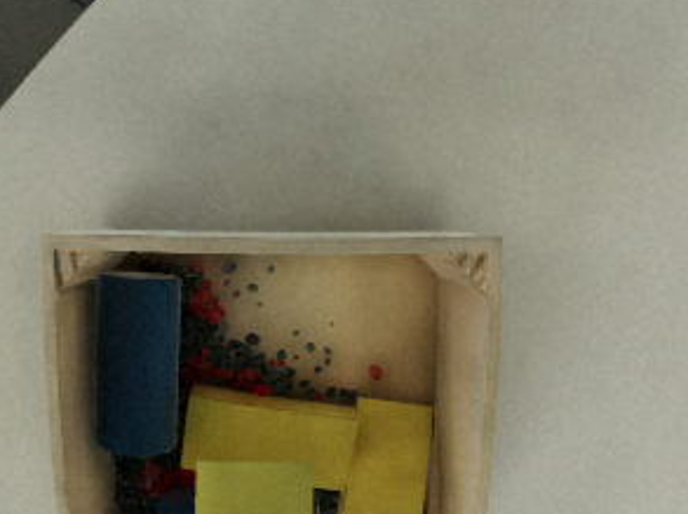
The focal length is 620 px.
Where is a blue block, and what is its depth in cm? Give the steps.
Location: (153, 388)
Opposite edges: (96, 362), (178, 364)
Apparent span = √((178 − 96)² + (364 − 362)²) = 82 px
Actual span ≈ 2.7 cm
Distance from the camera = focal length × actual span ÷ apparent span = 620 × 2.7 ÷ 82 = 20.4 cm
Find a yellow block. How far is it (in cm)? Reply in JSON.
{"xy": [374, 477], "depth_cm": 20.2}
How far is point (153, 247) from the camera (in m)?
0.17
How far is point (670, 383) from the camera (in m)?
0.22
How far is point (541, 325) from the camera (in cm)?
22.7
